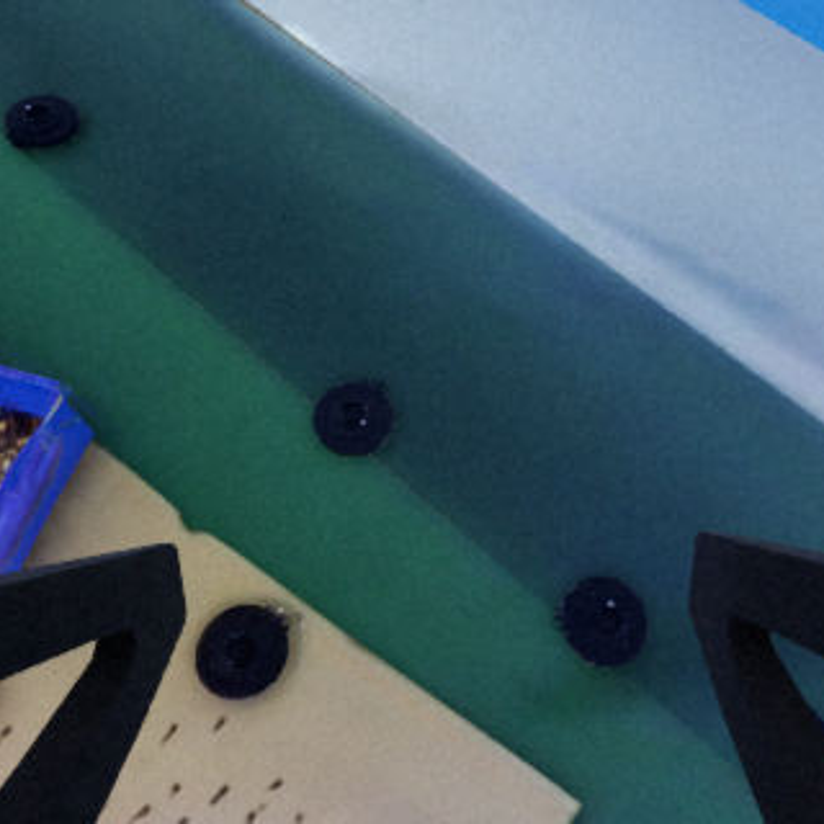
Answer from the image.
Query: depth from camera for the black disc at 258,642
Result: 35.0 cm
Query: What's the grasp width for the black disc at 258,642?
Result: 5.1 cm
